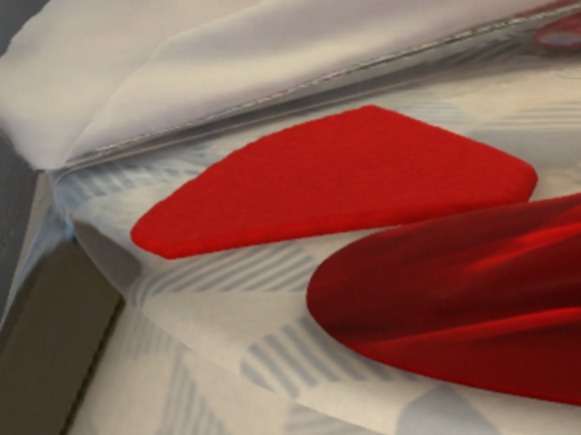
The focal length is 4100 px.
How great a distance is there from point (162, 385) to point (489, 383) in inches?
5.14

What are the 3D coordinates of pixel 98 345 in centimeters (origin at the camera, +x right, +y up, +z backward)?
(-6.2, -4.2, -133.3)

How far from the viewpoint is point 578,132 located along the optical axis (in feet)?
4.62

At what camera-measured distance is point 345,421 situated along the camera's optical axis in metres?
1.22

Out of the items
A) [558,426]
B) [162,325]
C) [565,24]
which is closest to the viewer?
[558,426]

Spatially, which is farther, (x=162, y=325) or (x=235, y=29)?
(x=235, y=29)

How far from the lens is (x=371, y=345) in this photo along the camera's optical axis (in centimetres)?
124.1

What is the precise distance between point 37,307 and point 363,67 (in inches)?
6.11

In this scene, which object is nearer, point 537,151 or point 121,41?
point 537,151

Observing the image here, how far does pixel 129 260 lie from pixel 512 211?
0.12m

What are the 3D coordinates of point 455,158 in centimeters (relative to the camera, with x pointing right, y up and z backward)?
(5.5, 2.0, -138.0)

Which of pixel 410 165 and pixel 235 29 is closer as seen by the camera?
pixel 410 165

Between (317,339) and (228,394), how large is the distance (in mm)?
32

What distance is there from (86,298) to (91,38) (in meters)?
0.19

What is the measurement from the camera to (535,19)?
1488mm

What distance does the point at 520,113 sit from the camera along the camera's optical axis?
56.35 inches

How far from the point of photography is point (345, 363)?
124.2cm

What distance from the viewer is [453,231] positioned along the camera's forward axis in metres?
1.31

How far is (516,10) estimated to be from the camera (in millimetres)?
1473

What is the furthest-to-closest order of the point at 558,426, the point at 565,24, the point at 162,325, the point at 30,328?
1. the point at 565,24
2. the point at 30,328
3. the point at 162,325
4. the point at 558,426

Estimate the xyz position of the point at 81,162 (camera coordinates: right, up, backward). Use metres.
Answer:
(-0.072, 0.019, -1.416)

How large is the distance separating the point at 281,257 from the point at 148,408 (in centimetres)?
6.9

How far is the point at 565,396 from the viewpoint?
119.6cm
